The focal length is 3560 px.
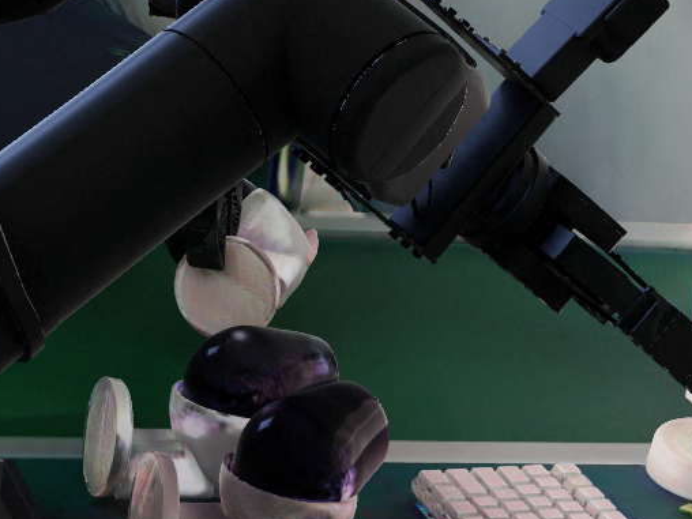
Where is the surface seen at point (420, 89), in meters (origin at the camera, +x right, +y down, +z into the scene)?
(0.033, -0.075, 1.560)

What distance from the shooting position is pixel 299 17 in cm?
156.6

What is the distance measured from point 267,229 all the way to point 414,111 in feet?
3.45

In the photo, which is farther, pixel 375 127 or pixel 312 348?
pixel 312 348

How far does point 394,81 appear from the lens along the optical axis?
154.2 cm

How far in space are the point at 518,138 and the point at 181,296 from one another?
90.1cm

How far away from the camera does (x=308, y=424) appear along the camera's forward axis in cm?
220.4

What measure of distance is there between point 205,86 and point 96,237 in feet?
0.27

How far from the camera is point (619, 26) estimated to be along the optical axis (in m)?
1.70

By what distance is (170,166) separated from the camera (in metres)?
1.54

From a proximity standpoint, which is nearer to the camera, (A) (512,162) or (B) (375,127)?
(B) (375,127)

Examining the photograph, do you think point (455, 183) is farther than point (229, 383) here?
No

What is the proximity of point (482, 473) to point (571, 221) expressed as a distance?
68.6cm

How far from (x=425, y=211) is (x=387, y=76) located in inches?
7.29

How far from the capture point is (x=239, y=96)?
155.6 centimetres

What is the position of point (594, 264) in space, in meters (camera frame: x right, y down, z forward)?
(0.119, 0.003, 1.700)

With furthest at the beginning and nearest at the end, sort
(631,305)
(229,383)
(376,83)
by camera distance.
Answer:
(229,383) > (631,305) > (376,83)

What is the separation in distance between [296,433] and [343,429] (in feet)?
0.11

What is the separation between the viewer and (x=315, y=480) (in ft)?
7.21

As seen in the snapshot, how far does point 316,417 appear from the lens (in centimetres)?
220.9

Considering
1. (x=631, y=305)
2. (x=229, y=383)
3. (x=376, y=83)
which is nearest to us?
(x=376, y=83)

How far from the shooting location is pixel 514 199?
1.71 m

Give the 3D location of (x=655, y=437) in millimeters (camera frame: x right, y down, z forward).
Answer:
(218, 126, 2499)
